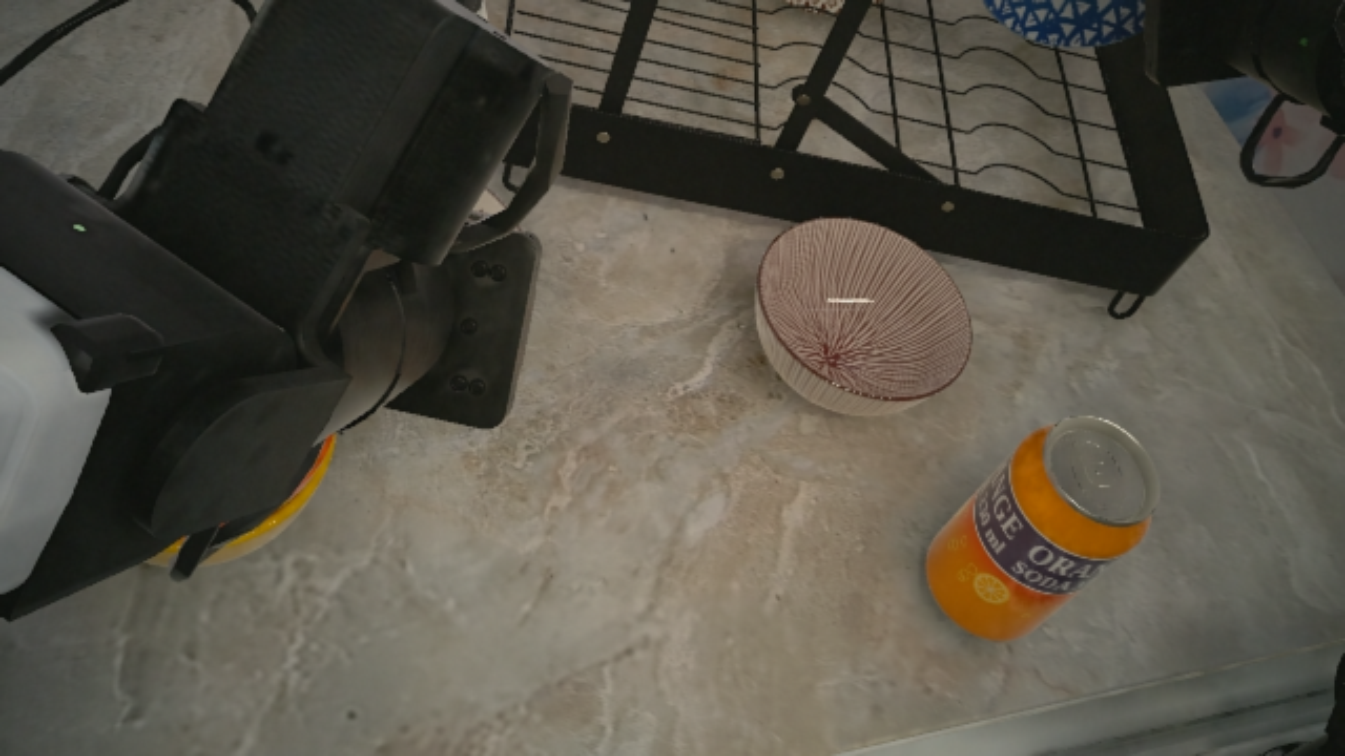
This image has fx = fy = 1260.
Give the true size of the orange soda can along its longest axis. A rough figure will do. Answer: 5 inches
Does the orange soda can stretch wider than 6 inches? Yes or no? Answer: no
How far apart, point to point, are the orange soda can located at <1079, 465> and the black dish rack located at <898, 196>? A rough figure will do. Answer: 8 inches
Could you estimate how far the striped bowl located at <896, 311> is from the camera? A rough figure will do. Answer: 27 inches
